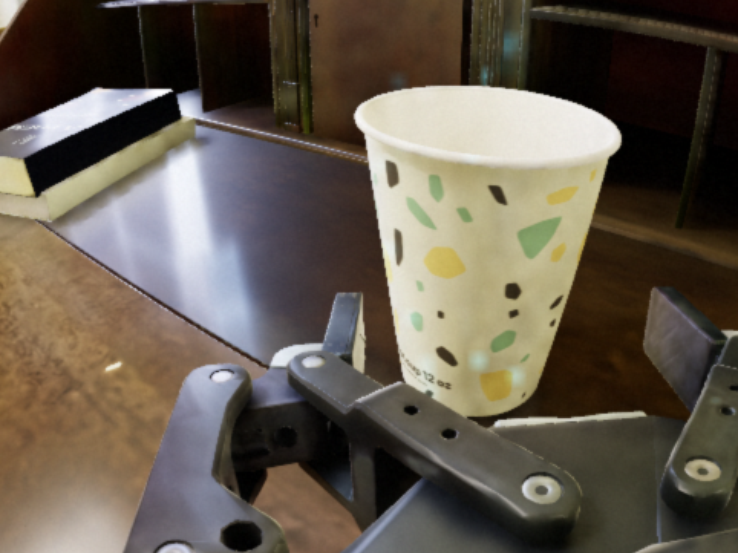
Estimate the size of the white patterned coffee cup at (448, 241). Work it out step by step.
Real span ≈ 12.2 cm
Edges: (403, 376), (501, 88)
Span in the image = √((501 − 403)² + (376 − 88)²) = 304 px
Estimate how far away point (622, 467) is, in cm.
8.4
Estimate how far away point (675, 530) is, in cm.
6.8
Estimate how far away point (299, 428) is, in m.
0.11
